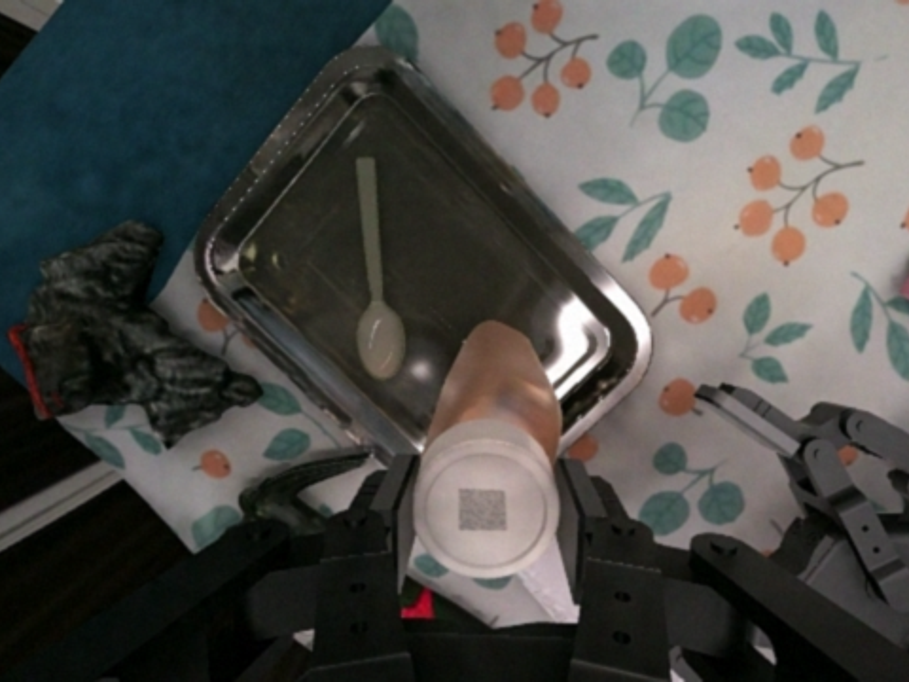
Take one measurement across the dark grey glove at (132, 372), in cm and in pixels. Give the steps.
Real size ≈ 13.9 cm
Edges: (66, 250), (173, 446)
Apparent size = √((173 − 66)² + (446 − 250)²) = 223 px
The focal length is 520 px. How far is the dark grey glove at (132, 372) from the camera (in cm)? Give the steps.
Depth = focal length × real size ÷ apparent size = 520 × 13.9 ÷ 223 = 32.4 cm
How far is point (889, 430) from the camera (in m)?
0.199
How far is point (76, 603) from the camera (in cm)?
50.2
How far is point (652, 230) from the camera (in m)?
0.328
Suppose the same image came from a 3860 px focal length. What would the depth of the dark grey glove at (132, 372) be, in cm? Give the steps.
Depth = focal length × real size ÷ apparent size = 3860 × 13.9 ÷ 223 = 240.6 cm
